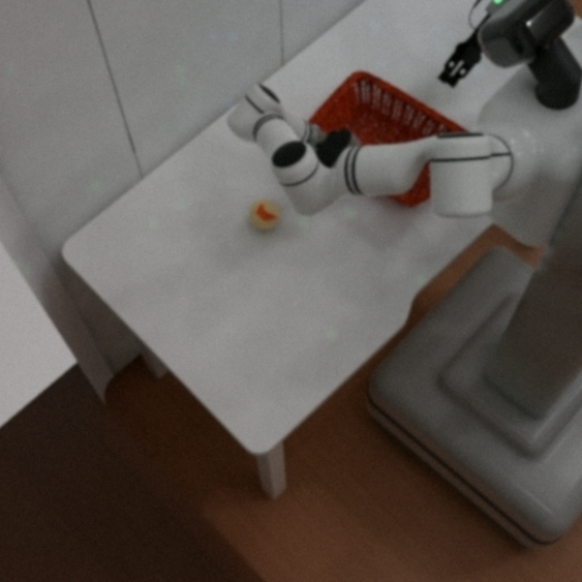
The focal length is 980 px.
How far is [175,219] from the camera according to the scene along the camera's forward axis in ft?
6.360

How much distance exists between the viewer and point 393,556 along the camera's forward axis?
2.397 metres

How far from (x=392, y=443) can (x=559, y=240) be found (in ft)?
3.473

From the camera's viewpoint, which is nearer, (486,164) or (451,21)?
(486,164)

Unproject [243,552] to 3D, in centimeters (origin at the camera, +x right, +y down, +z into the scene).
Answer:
(-11.7, 64.1, 240.5)

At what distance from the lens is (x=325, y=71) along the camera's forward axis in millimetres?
2073

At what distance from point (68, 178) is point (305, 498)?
3.548 ft

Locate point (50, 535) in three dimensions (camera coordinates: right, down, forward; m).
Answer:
(-0.596, 0.606, 2.427)

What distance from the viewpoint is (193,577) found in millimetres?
2383

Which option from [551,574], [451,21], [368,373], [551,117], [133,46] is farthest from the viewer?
[368,373]

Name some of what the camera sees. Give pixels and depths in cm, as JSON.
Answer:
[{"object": "round pastry", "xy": [266, 219], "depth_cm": 188.4}]

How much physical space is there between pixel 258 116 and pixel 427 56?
24.60 inches

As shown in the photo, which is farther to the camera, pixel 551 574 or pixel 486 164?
pixel 551 574

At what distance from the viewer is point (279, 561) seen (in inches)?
94.30

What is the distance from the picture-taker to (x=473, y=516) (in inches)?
95.79

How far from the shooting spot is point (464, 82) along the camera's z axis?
81.02 inches

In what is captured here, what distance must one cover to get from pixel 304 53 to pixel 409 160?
2.698 feet

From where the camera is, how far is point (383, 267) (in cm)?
189.2
